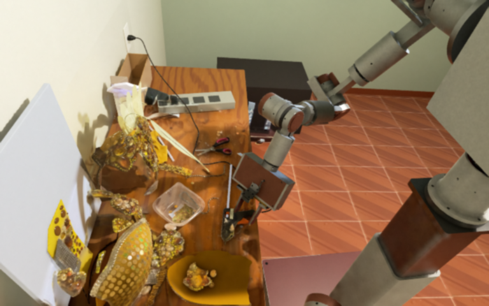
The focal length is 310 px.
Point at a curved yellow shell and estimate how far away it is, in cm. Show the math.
Pixel: (235, 271)
Edges: (166, 277), (248, 277)
Size in the image = 248 - 166 = 82 px
Actual size ≈ 21.5 cm
Depth = focal length · actual size / size in the image = 310 · 21.5 / 82 = 81.3 cm
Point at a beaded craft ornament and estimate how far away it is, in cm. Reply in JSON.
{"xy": [116, 149], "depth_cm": 81.2}
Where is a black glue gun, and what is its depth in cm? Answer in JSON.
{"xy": [228, 222], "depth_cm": 93.2}
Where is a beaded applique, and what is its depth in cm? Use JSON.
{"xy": [75, 286], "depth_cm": 67.8}
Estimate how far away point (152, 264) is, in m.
0.833
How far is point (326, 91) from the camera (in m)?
1.003
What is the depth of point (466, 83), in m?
0.571
